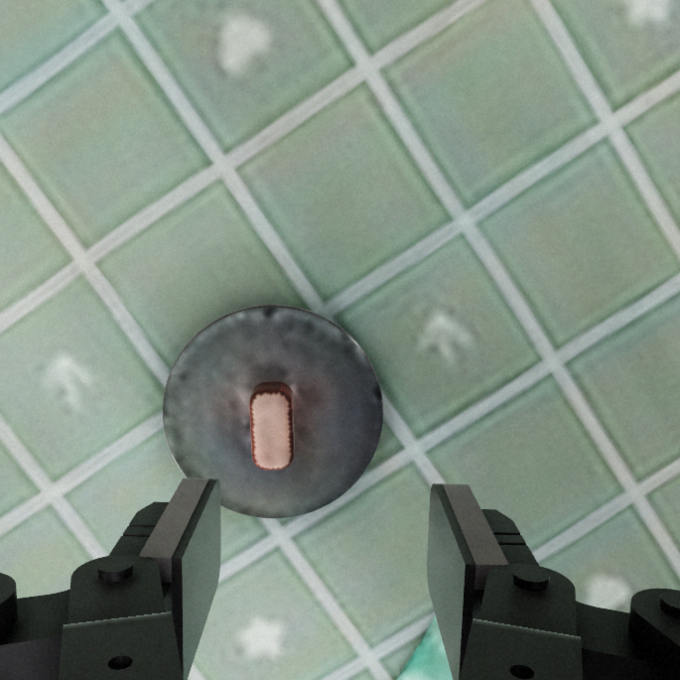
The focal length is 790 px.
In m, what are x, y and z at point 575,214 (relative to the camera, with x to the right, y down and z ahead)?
(0.067, -0.036, 0.228)

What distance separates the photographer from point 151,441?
0.236 meters

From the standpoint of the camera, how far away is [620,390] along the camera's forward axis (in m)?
0.238

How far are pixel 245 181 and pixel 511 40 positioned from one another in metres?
0.083

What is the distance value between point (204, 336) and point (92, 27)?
0.089 m

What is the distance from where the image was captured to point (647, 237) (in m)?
0.230

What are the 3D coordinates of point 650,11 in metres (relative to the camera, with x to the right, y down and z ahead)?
(0.085, -0.090, 0.218)

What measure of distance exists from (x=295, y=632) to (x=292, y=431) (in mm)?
79

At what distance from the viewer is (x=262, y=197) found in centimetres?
22.4

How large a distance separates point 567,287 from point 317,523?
0.103 meters

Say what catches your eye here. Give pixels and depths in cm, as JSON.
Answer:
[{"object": "dark grey pot lid", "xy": [259, 423], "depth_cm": 20.6}]

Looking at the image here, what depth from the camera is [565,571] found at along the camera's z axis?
0.249 m

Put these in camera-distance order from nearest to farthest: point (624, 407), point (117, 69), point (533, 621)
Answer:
point (533, 621) < point (117, 69) < point (624, 407)

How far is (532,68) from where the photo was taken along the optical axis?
22.0 centimetres

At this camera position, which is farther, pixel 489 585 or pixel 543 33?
pixel 543 33

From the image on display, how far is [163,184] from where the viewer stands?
22.2 cm

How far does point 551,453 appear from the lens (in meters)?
0.241

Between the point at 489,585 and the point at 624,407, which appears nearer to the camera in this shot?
the point at 489,585
